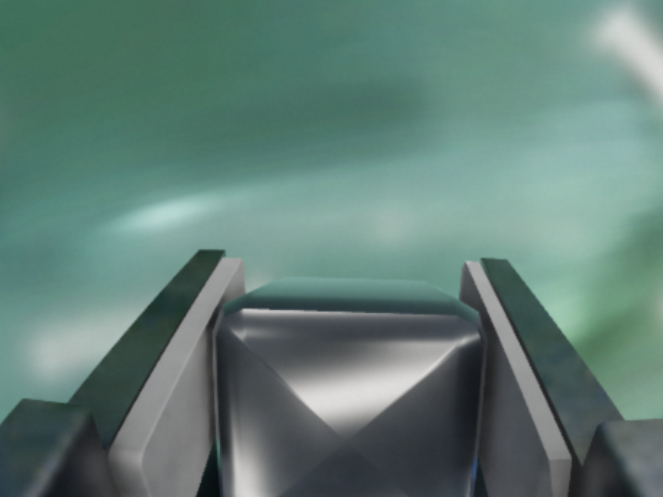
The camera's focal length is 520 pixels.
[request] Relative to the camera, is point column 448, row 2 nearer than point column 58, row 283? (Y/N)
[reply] N
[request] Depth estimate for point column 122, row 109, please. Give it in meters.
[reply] around 0.14 meters
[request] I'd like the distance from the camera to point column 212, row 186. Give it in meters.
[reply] around 0.14 meters
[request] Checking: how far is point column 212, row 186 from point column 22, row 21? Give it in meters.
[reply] around 0.08 meters
